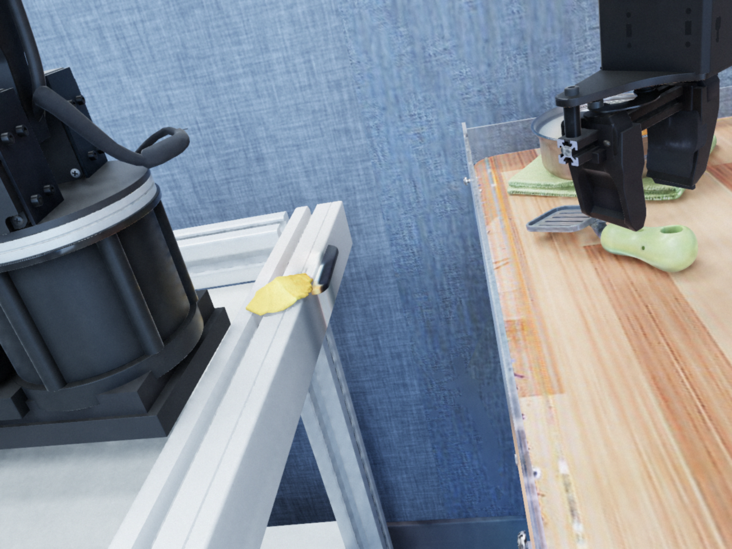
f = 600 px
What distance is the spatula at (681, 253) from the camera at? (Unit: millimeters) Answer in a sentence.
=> In this image, the depth of the spatula at (681, 253) is roughly 278 millimetres.
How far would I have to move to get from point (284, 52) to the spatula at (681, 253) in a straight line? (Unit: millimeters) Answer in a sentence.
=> From point (284, 52) to the spatula at (681, 253) it is 380 millimetres.
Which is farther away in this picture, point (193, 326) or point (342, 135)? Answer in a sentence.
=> Of point (193, 326) and point (342, 135), the camera is farther from point (342, 135).
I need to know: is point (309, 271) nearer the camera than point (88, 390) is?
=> no
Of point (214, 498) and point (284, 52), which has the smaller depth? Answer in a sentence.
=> Point (214, 498) and point (284, 52) differ in depth, and the closer of them is point (214, 498).
